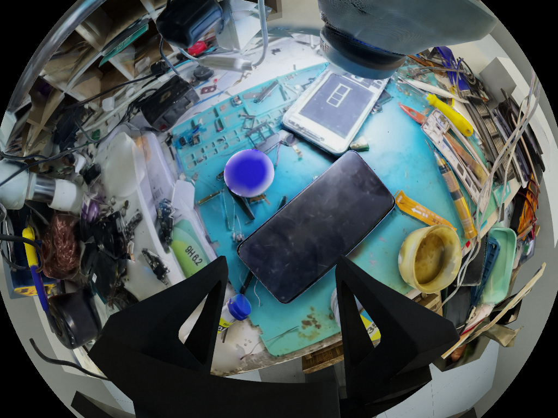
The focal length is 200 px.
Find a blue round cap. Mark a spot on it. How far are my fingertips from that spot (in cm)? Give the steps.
Where the fingertips would meet: at (281, 264), depth ≈ 11.4 cm
Blue round cap: at (248, 164), depth ≈ 19.0 cm
Forward = object depth − fingertip depth = 19.0 − 11.4 = 7.6 cm
Right of the fingertips ≈ -3.1 cm
Down from the fingertips ≈ -7.6 cm
Distance = √(forward² + right² + down²) = √(7.6² + (-3.1)² + (-7.6)²) = 11.2 cm
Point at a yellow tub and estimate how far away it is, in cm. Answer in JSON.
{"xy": [433, 262], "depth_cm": 17.6}
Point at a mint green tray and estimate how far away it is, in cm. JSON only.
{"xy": [495, 234], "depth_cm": 25.1}
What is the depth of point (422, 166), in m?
0.198
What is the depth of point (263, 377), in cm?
63.2
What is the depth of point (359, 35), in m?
0.072
